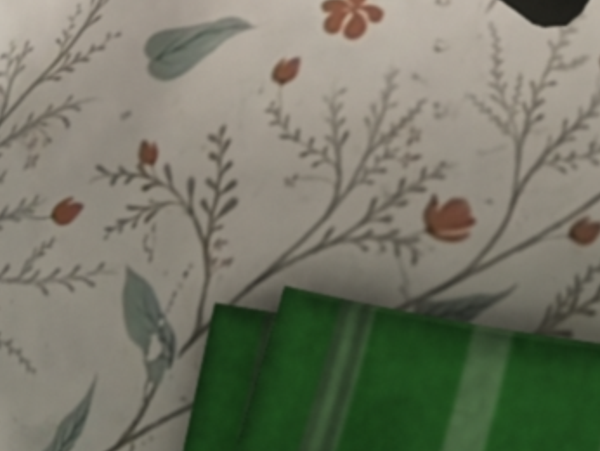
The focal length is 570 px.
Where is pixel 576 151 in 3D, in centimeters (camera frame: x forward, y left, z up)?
(12.0, -6.4, 1.5)

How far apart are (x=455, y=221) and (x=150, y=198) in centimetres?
7.4

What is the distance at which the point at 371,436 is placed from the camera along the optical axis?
0.098 m

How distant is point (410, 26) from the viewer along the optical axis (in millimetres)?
138

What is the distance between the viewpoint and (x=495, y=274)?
11.8 centimetres

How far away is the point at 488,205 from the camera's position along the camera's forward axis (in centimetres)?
12.2

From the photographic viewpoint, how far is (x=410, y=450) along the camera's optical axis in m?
0.095

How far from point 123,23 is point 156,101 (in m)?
0.033

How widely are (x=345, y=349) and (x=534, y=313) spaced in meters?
0.042

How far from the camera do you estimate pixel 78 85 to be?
0.156 meters

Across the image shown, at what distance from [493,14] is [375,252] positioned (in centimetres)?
6.8

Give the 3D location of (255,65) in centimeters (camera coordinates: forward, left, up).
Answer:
(14.4, 1.1, 4.2)

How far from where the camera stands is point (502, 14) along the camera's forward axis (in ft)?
0.437

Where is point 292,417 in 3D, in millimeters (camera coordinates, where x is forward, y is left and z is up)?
(106, 1, -37)

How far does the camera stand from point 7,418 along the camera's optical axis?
5.19 inches

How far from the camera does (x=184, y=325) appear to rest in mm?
130
